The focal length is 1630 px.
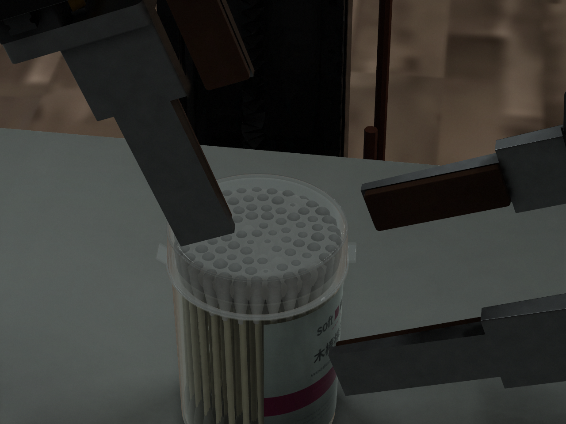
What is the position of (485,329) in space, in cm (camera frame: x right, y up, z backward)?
(5.7, -3.3, -45.7)

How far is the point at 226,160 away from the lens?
0.674 metres

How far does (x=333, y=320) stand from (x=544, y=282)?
127 millimetres

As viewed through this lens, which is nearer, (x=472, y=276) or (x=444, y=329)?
(x=444, y=329)

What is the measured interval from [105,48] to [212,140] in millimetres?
859

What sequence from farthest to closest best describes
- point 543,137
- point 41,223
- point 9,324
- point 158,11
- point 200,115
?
1. point 200,115
2. point 158,11
3. point 41,223
4. point 9,324
5. point 543,137

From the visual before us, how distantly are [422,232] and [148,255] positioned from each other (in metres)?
0.106

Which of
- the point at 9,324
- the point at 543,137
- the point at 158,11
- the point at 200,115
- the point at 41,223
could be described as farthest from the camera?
the point at 200,115

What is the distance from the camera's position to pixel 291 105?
1246mm

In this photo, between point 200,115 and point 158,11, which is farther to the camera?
point 200,115

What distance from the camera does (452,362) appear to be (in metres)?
0.467

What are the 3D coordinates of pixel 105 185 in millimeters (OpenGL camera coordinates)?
(-72, 11, -659)

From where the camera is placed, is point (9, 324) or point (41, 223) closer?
point (9, 324)

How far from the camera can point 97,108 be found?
1.410 feet

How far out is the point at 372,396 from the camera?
1.829 ft

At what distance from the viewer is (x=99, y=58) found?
42.0 centimetres

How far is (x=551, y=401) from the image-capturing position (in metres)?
0.556

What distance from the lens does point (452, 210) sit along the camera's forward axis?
1.762 ft

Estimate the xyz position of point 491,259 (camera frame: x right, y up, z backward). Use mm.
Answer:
(79, -18, -620)

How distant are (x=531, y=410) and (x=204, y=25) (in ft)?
0.564

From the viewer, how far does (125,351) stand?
576mm

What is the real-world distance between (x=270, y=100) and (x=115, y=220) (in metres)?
0.616

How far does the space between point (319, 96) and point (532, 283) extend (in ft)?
2.010
